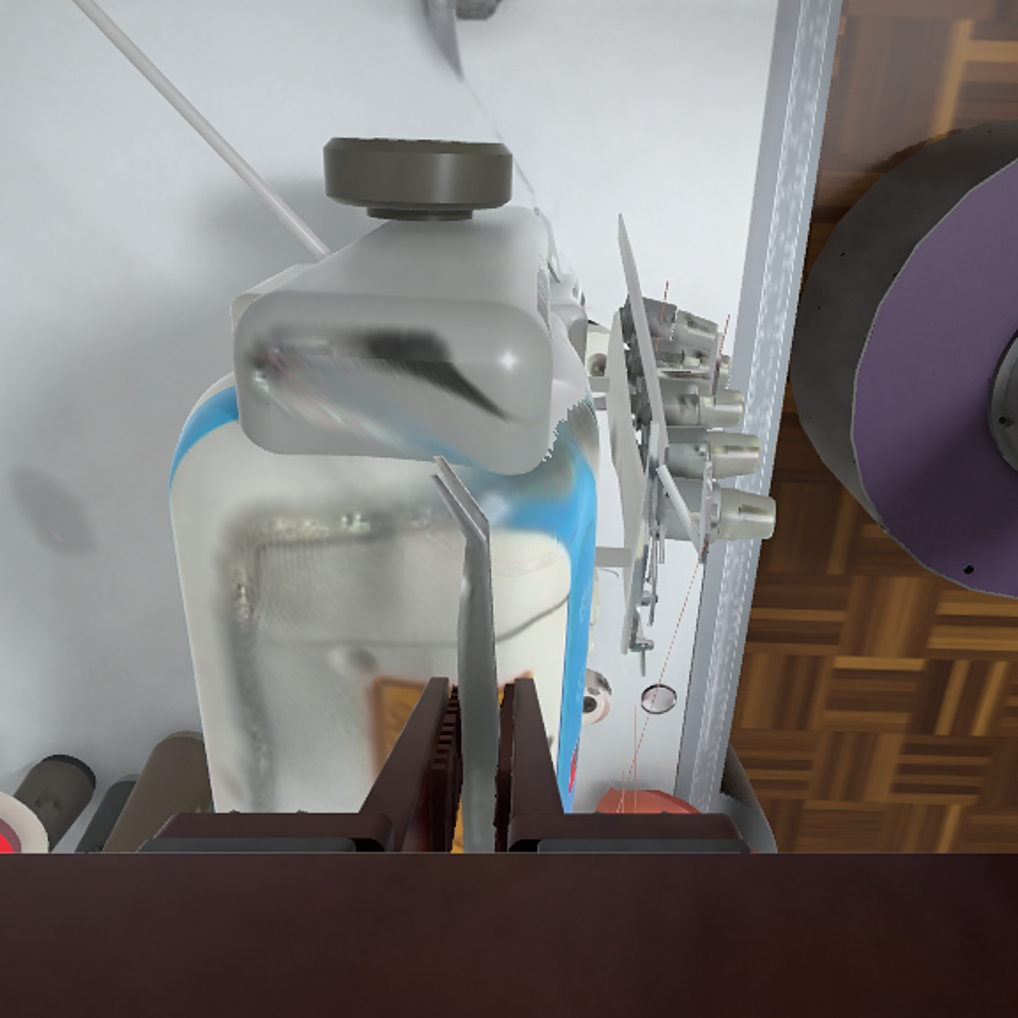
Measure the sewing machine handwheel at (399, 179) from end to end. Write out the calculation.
Actual size ~ 7.3 cm
Opposite edges: (325, 179), (512, 179)
Size in pixels = 512 - 325 = 187 px
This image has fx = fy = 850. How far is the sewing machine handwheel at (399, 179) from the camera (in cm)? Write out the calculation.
Depth = focal length * actual size / size in pixels = 850 * 7.3 / 187 = 33.2 cm
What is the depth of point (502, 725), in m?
0.149
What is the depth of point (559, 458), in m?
0.204
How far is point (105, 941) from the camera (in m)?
0.071
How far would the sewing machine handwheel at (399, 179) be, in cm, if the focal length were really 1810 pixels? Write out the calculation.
Depth = focal length * actual size / size in pixels = 1810 * 7.3 / 187 = 70.7 cm
